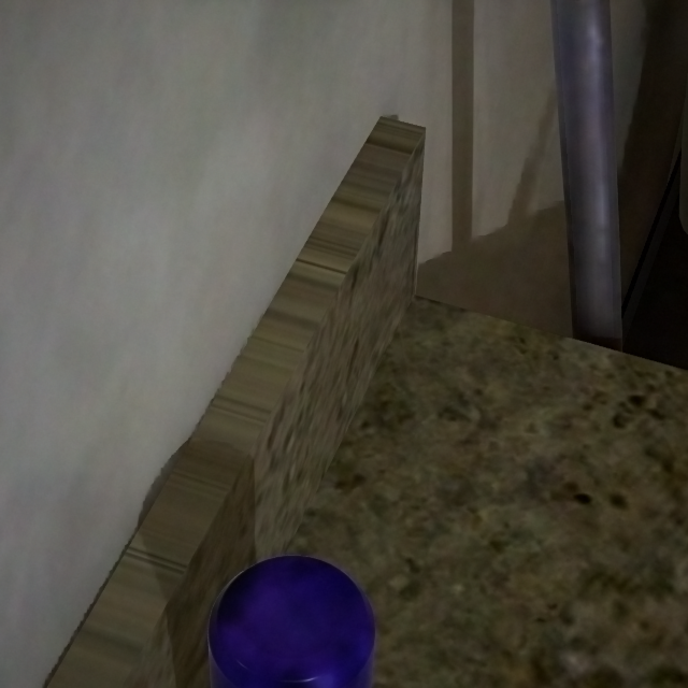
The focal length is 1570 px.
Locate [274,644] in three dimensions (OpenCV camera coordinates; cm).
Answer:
(-1.5, 6.3, 33.1)

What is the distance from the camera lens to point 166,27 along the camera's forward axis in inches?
12.98

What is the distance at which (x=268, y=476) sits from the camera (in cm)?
44.2

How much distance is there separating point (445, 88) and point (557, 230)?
0.42 m

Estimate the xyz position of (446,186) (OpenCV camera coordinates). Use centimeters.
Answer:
(4.2, -6.4, 64.1)

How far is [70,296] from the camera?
0.32 m

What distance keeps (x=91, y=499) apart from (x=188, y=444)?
56mm

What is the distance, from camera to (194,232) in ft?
1.24

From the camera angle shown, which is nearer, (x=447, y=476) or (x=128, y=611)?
(x=128, y=611)

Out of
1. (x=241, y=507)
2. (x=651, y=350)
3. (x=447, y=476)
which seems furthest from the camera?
(x=651, y=350)

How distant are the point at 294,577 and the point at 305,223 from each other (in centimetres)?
15.1

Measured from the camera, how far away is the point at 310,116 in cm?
44.1

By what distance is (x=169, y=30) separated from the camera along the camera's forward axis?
332 mm

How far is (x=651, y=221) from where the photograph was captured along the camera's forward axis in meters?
1.70

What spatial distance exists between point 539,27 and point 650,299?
107.2 cm

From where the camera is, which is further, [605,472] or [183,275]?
[605,472]

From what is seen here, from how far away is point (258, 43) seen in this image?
385mm
